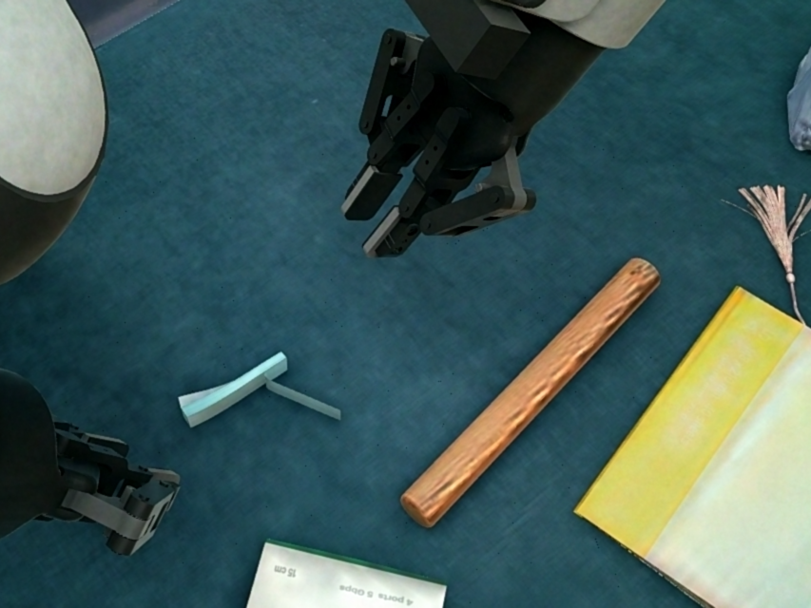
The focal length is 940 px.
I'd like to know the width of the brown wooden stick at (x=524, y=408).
2.5 centimeters
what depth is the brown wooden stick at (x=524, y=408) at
60.0 centimeters
